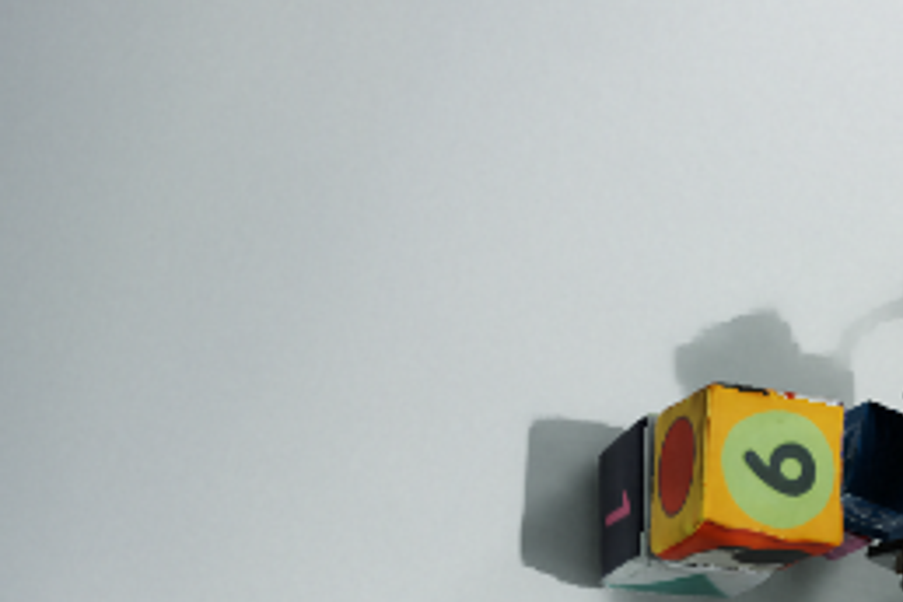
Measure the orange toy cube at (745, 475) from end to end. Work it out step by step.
True size: about 10.0 cm
Endpoints: (655, 473), (839, 478)
Size in pixels = sqrt((839 - 655)^2 + (478 - 473)^2) = 184 px
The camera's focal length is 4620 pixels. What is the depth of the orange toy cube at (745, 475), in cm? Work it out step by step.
Depth = focal length * true size / size in pixels = 4620 * 10.0 / 184 = 251.1 cm
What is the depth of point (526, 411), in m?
2.484
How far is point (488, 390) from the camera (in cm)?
247.6
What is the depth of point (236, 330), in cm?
242.1
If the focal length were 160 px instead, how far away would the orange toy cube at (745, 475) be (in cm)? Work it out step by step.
Depth = focal length * true size / size in pixels = 160 * 10.0 / 184 = 8.7 cm
